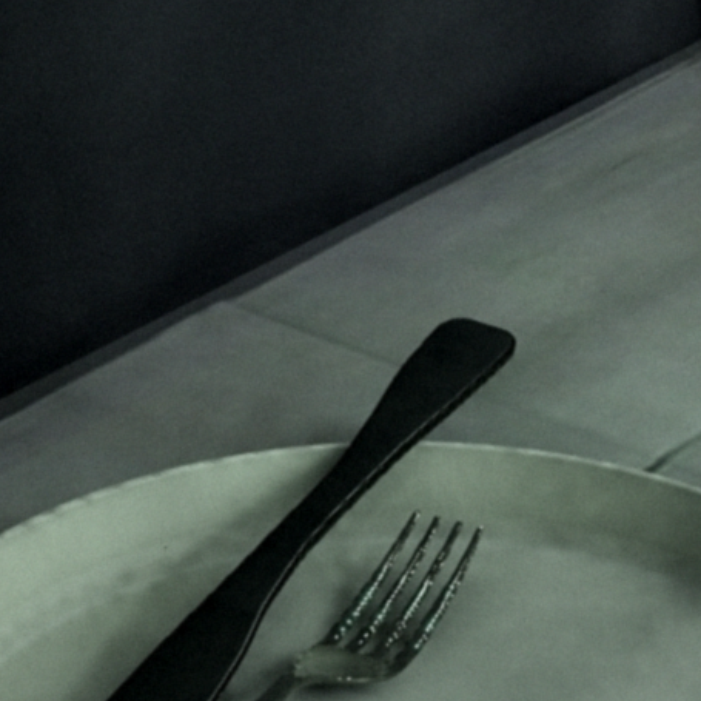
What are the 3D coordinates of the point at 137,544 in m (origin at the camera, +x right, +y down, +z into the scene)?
(-0.053, 0.049, 0.767)

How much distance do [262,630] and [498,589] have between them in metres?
0.061

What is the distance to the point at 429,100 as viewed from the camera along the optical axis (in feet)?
3.404

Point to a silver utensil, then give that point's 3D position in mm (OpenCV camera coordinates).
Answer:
[348, 663], at (0, 74, 723)

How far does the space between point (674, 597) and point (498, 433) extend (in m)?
0.100

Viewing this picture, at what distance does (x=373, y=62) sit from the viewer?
3.291 feet

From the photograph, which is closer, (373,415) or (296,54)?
(373,415)

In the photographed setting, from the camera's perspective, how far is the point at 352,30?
989 millimetres

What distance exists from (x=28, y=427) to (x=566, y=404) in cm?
15.0

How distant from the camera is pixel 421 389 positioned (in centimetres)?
79.7

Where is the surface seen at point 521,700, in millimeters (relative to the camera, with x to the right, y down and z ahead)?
(40, 82, 715)

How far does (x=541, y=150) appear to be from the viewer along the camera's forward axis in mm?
1014

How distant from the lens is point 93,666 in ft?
2.395

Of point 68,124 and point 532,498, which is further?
point 68,124

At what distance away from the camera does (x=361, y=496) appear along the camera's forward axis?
764mm

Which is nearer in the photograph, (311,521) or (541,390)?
(311,521)

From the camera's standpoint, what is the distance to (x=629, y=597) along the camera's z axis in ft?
2.479

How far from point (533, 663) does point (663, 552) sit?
0.055m
